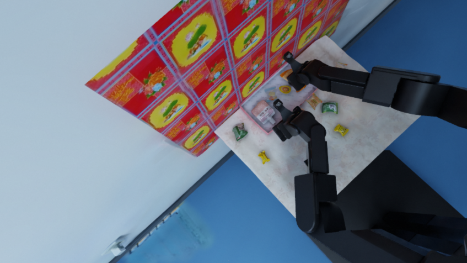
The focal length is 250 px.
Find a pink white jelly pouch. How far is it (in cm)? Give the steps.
Pixel: (264, 109)
Endpoints: (256, 105), (272, 120)
Span in pixels = √((272 − 256)² + (120 − 105)²) = 22 px
Actual span ≈ 8.9 cm
Distance = focal length × actual span / span in pixels = 250 × 8.9 / 22 = 101.1 cm
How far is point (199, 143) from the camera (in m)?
1.06
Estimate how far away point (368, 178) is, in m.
1.29
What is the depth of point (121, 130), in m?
0.62
